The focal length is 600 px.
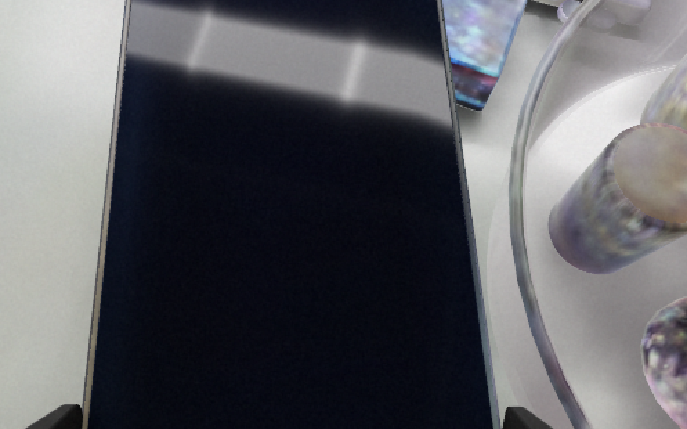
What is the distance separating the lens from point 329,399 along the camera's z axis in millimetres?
108

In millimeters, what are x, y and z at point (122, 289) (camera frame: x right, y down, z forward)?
(-43, 15, 114)

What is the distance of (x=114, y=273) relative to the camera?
0.116 meters

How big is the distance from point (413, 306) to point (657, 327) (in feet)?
0.300

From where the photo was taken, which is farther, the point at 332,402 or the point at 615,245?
the point at 615,245

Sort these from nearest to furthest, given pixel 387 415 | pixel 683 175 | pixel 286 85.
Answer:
pixel 387 415
pixel 286 85
pixel 683 175

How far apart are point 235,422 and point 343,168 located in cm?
5.5

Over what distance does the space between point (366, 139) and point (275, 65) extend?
2.7cm

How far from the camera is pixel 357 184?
0.126 meters

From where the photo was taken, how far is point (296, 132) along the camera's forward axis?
130mm

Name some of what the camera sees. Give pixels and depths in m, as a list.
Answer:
- small cylinder (618, 193): 0.154 m

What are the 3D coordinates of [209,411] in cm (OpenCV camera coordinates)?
(-2.4, 3.5, 10.6)

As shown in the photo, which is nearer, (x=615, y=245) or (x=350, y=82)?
(x=350, y=82)

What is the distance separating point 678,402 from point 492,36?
0.120 m

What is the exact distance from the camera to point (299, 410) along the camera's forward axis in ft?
0.352

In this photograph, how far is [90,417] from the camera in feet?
0.344

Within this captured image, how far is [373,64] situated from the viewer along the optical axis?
5.42 inches

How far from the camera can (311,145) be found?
0.129 meters
